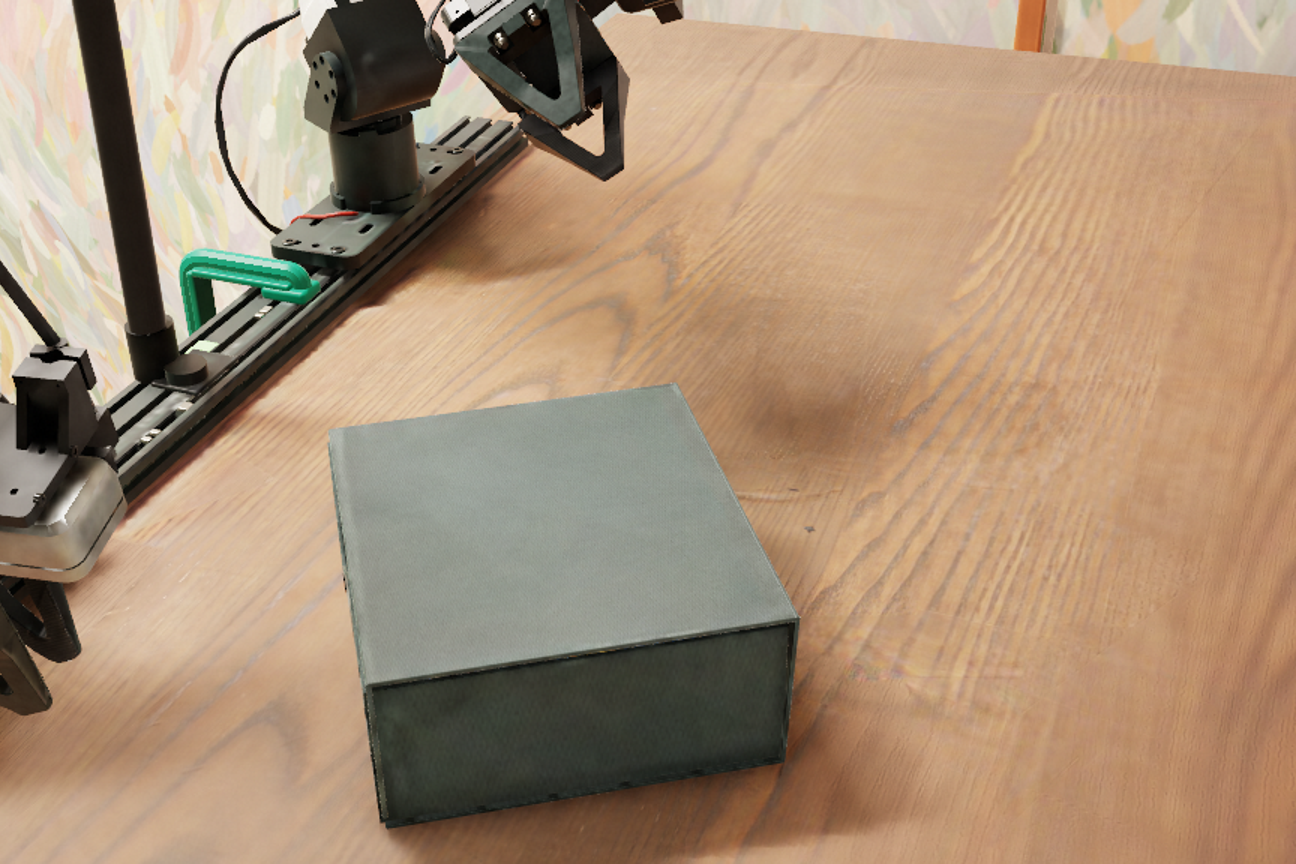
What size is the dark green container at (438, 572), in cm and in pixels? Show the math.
Actual span ~ 18.4 cm
Edges: (352, 629), (772, 566)
Span in the image = sqrt((772 - 352)**2 + (629 - 566)**2) = 425 px
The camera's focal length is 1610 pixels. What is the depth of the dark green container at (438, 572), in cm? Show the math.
Depth = focal length * actual span / span in the image = 1610 * 18.4 / 425 = 69.7 cm
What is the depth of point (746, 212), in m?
1.213
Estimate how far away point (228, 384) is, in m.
0.989
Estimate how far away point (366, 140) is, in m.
1.125
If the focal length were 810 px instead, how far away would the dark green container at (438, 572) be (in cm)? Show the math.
Depth = focal length * actual span / span in the image = 810 * 18.4 / 425 = 35.1 cm
